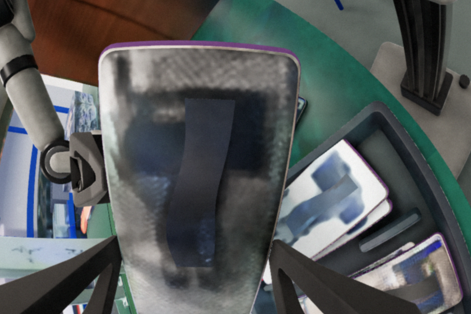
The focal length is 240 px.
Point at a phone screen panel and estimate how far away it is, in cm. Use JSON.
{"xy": [205, 166], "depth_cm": 8.9}
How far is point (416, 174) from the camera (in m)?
0.146
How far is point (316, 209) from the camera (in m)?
0.203
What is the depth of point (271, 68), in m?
0.077
